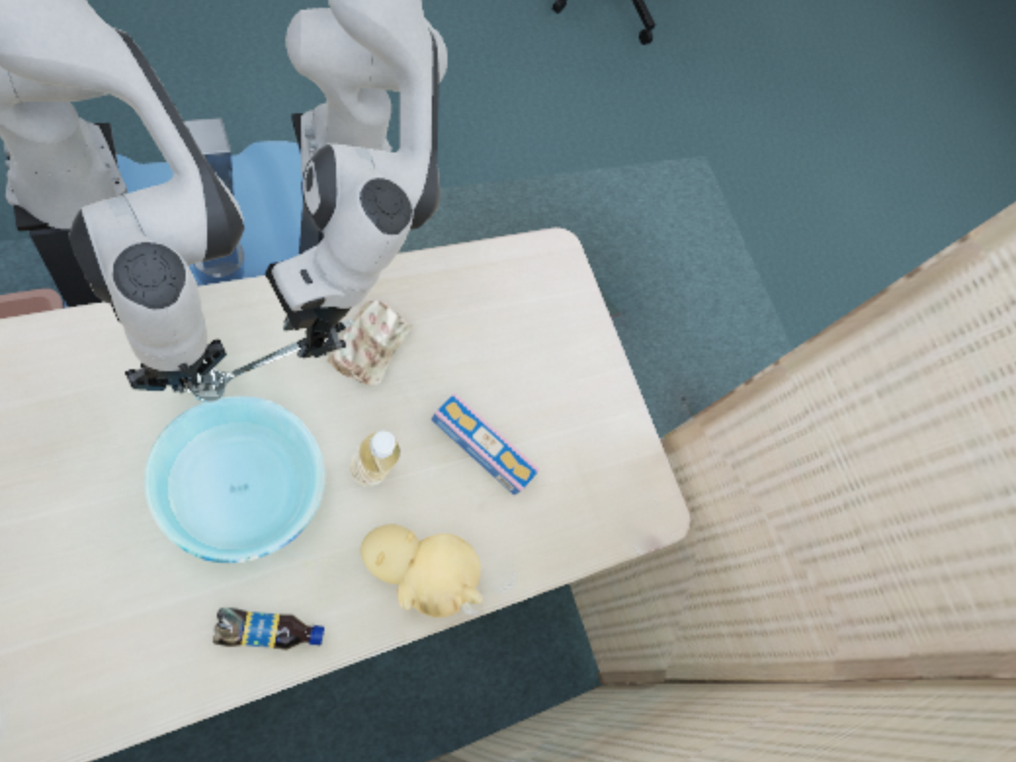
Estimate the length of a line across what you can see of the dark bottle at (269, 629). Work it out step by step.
Physical span ≈ 14.0 cm
Opposite edges: (215, 626), (310, 632)
Apparent span = √((310 - 215)² + (632 - 626)²) = 95 px
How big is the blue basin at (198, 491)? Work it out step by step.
Physical span ≈ 26.3 cm
Opposite edges: (234, 396), (234, 562)
Apparent span = 562 - 396 = 166 px
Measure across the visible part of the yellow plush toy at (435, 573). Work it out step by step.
Physical span ≈ 19.0 cm
Opposite edges: (363, 561), (478, 581)
Apparent span = √((478 - 363)² + (581 - 561)²) = 117 px
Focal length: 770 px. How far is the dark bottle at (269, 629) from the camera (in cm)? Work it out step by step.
Depth = focal length · physical span / apparent span = 770 · 14.0 / 95 = 113.5 cm
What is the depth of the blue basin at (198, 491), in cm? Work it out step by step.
Depth = focal length · physical span / apparent span = 770 · 26.3 / 166 = 122.0 cm
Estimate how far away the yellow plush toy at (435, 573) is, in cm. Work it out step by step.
Depth = focal length · physical span / apparent span = 770 · 19.0 / 117 = 125.0 cm
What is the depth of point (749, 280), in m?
2.770
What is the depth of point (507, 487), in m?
1.412
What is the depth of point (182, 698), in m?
1.148
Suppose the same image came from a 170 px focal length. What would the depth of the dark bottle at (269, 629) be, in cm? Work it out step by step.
Depth = focal length · physical span / apparent span = 170 · 14.0 / 95 = 25.1 cm
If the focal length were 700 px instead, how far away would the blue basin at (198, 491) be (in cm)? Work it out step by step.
Depth = focal length · physical span / apparent span = 700 · 26.3 / 166 = 110.9 cm
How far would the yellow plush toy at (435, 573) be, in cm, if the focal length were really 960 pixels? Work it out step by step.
Depth = focal length · physical span / apparent span = 960 · 19.0 / 117 = 155.9 cm
